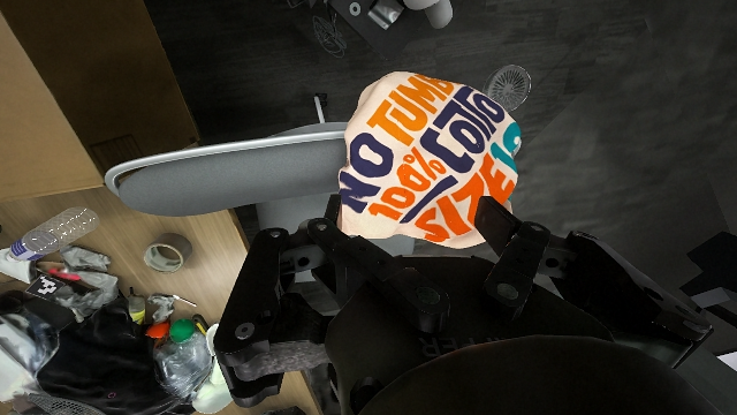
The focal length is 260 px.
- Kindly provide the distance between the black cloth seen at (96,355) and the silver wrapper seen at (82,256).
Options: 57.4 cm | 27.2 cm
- 27.2 cm
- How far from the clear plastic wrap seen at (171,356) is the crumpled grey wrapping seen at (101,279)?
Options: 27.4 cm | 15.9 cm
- 27.4 cm
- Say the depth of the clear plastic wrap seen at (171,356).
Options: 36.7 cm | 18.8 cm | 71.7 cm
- 71.7 cm
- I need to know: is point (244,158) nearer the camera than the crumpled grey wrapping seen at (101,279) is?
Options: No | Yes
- Yes
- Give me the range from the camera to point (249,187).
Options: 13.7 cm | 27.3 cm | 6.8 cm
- 27.3 cm
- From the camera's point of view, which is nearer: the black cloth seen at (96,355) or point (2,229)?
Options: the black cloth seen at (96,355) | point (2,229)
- point (2,229)
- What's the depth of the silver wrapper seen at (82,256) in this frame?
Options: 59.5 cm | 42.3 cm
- 59.5 cm
